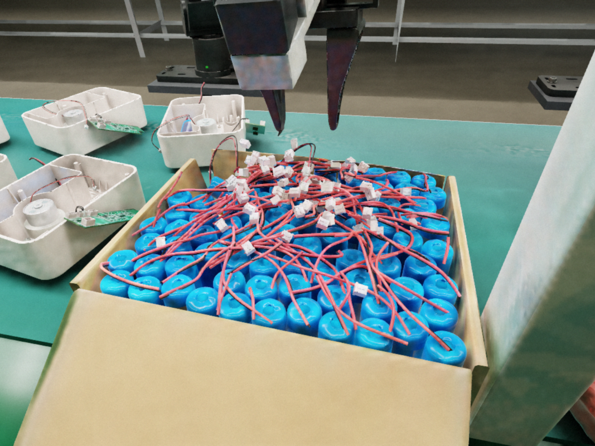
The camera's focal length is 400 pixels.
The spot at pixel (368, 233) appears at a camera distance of 24 cm.
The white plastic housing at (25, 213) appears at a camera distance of 32 cm.
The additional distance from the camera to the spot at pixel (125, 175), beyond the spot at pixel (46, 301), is 7 cm.
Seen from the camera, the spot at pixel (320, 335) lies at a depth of 20 cm.
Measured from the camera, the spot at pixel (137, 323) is 20 cm away.
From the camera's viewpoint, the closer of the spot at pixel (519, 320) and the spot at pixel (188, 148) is the spot at pixel (519, 320).
